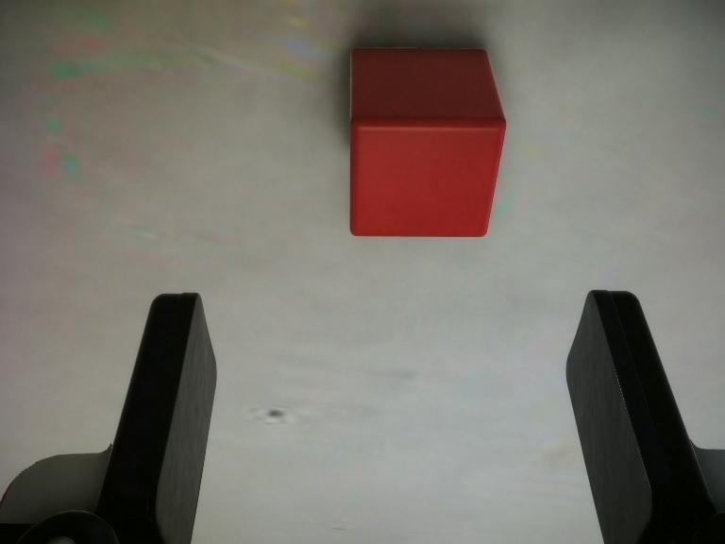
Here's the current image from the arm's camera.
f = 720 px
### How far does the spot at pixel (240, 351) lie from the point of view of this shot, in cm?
Its depth is about 22.5 cm.

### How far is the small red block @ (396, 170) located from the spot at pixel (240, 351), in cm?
10.6 cm or so.

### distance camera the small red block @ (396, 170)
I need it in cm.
Close to 14.0 cm.

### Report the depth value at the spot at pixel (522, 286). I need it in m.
0.205 m from the camera.

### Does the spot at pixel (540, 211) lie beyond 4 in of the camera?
yes

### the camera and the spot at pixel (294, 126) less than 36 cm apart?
yes

